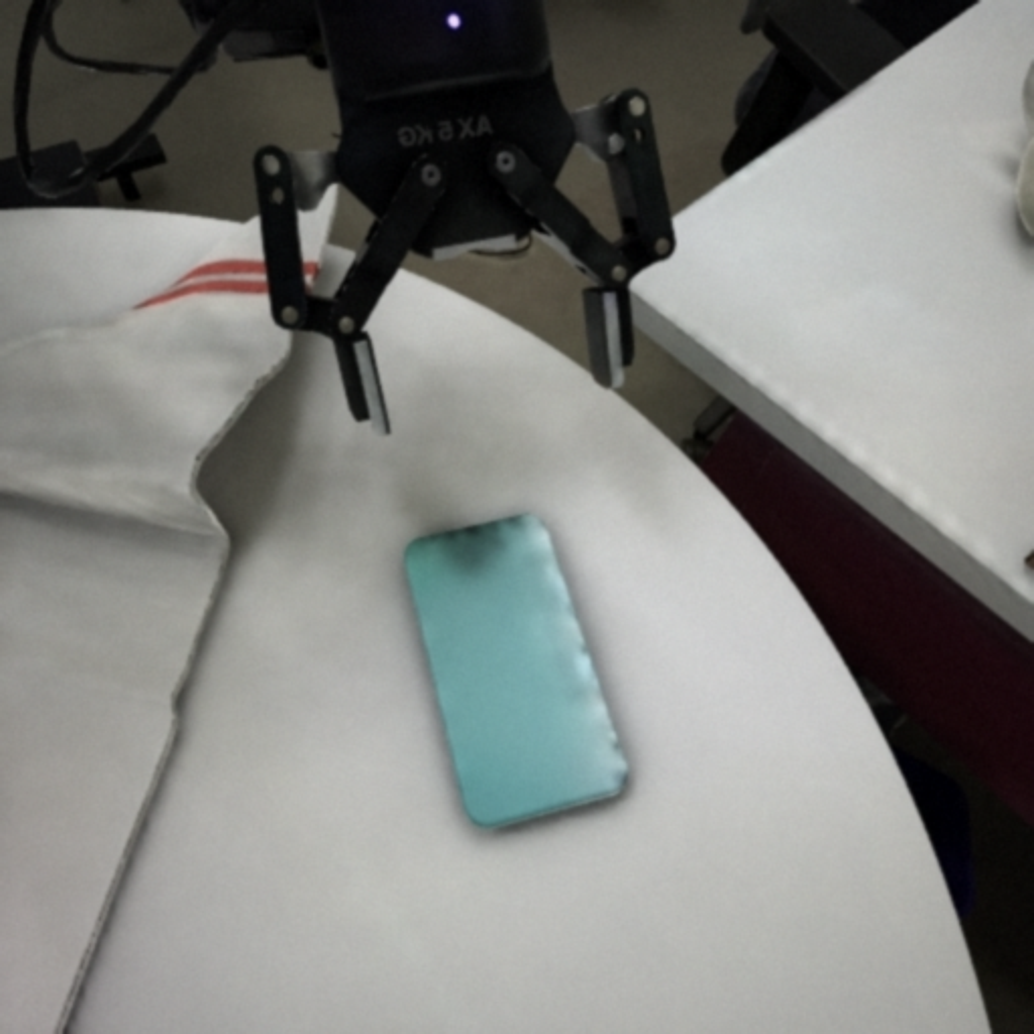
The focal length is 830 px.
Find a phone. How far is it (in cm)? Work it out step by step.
Pixel: (544, 752)
Opposite edges: (480, 523), (552, 811)
Size in the image = sqrt((552 - 480)^2 + (811 - 523)^2) = 297 px
Actual size ≈ 13.7 cm
Depth = focal length * actual size / size in the image = 830 * 13.7 / 297 = 38.3 cm
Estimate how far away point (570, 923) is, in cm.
33.2
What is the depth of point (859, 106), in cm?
59.4
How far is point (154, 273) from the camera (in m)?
0.498
